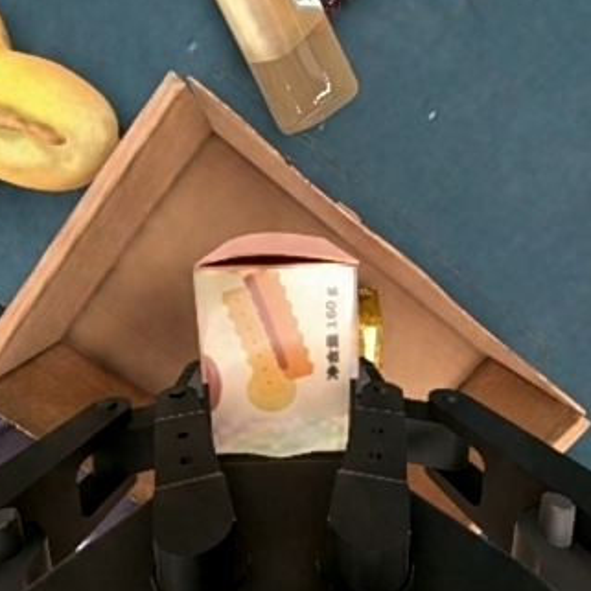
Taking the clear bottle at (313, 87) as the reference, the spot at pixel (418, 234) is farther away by 0.098 m.
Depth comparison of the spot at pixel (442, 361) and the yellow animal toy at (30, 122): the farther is the spot at pixel (442, 361).
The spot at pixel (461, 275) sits 0.365 m from the camera.
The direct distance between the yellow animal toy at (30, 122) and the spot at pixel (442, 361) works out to 0.391 m.
